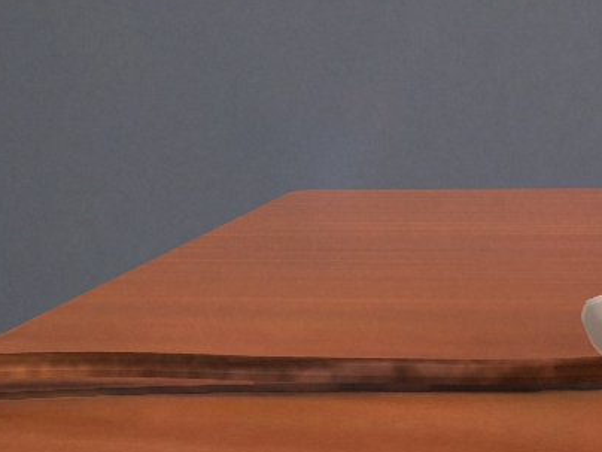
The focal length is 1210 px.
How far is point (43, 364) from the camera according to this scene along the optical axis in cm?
15.7

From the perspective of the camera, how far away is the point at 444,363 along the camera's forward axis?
0.154 m

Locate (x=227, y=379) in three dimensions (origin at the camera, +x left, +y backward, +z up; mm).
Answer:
(10, -157, -20)

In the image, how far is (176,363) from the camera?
15.7 cm

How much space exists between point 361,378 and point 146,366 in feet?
0.092

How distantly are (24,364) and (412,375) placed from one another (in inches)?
1.97

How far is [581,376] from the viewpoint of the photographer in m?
0.152

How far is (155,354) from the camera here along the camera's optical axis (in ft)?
0.518

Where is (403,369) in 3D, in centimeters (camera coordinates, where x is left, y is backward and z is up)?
(-1.3, -15.5, -1.8)

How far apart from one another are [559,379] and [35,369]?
68 mm

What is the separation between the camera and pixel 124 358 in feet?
0.515

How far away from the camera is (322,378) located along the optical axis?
6.14 inches

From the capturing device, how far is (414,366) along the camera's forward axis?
0.154 m
